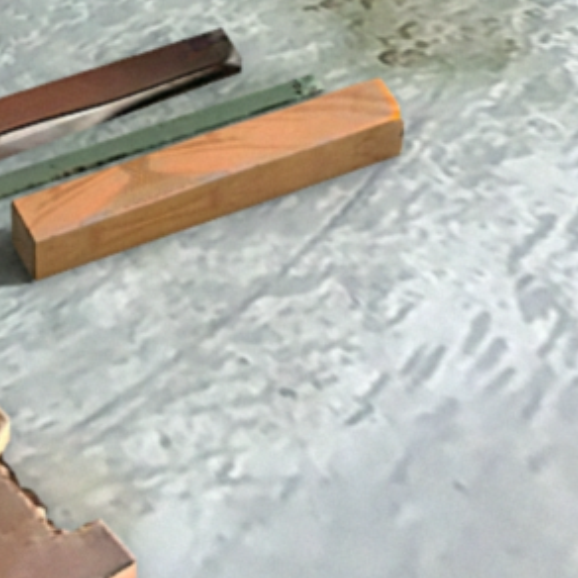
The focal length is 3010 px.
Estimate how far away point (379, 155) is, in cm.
229.8
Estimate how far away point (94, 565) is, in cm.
203.3
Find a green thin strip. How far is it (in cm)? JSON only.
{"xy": [264, 101], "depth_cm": 233.4}
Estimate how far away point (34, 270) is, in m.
2.21
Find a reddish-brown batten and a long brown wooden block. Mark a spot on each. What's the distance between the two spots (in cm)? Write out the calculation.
Reddish-brown batten: at (94, 97), depth ≈ 231.0 cm
Long brown wooden block: at (97, 206), depth ≈ 220.2 cm
Gap across the image ≈ 8.7 cm
Depth gap = 231.0 - 220.2 = 10.8 cm
Total distance = √(gap across the image² + depth gap²) = √(8.7² + 10.8²) = 13.9 cm
